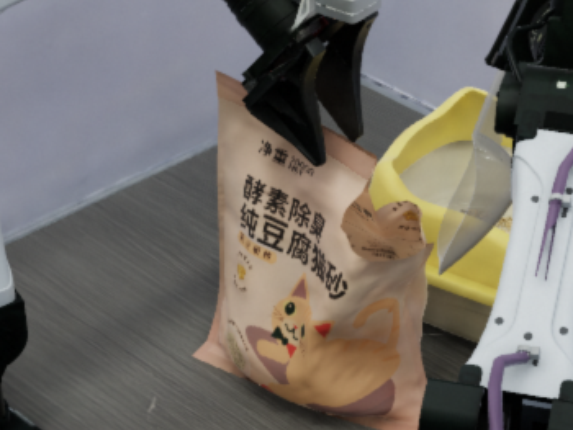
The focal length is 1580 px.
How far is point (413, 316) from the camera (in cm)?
145.6
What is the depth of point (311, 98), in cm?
133.0
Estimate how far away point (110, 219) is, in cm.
176.8
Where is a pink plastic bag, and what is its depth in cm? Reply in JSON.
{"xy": [280, 309], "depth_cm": 145.6}
